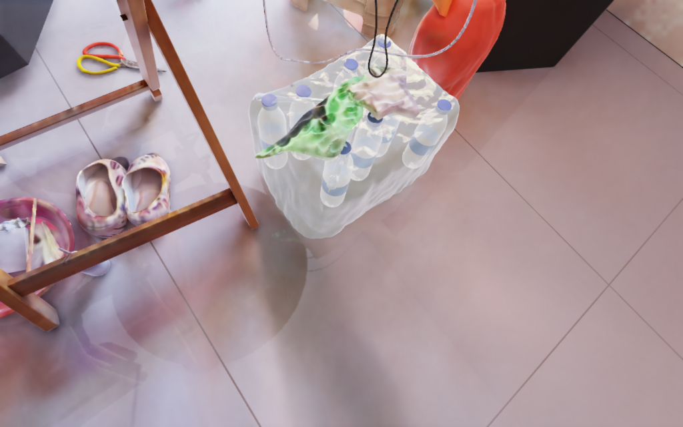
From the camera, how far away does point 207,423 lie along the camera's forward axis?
548 mm

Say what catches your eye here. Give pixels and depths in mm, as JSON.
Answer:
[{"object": "chopstick", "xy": [29, 265], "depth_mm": 576}, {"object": "crumpled beige cloth", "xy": [380, 95], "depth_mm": 571}, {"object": "patterned slipper", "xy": [153, 179], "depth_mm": 700}]

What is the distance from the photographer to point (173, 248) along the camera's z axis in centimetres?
65.4

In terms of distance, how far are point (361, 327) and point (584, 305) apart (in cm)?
49.9

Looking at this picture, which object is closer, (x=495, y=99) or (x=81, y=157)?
(x=81, y=157)

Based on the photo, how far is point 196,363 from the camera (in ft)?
1.90

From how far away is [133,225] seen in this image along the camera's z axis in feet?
2.17

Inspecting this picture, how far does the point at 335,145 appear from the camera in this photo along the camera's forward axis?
520 millimetres

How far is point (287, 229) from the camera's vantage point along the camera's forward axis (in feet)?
2.29

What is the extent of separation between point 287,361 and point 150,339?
0.25 meters

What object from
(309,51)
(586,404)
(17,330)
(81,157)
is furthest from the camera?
(309,51)

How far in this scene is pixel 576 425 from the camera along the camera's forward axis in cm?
61.7

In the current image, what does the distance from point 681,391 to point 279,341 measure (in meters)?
0.82

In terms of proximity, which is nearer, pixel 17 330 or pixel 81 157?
pixel 17 330

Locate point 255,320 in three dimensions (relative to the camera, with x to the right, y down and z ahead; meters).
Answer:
(-0.164, 0.203, 0.620)

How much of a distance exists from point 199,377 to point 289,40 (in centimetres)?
85.3

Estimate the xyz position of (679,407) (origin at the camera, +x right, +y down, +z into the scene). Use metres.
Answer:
(0.675, 0.388, 0.654)

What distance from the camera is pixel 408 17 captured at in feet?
3.35
